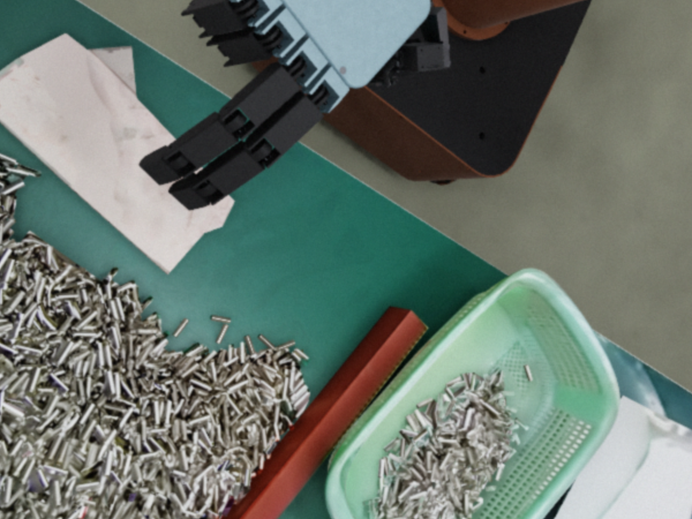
How far is the point at <670, 305> to the point at <621, 338>?
A: 0.05 meters
B: 0.12 meters
C: 0.18 meters
D: 0.08 meters
C: 0.18 meters
Straight-line distance, the whitish folded sheet located at <69, 111> to the red brown bar located at <396, 336>?
A: 0.11 meters
B: 0.16 meters
C: 0.34 meters
D: 0.23 meters
C: 0.34 meters
Straight-line distance, the green perforated basket located at <532, 324> to the point at <655, 163>?
A: 0.68 meters
B: 1.33 meters
C: 0.35 meters
D: 2.60 meters
B: 1.33 meters
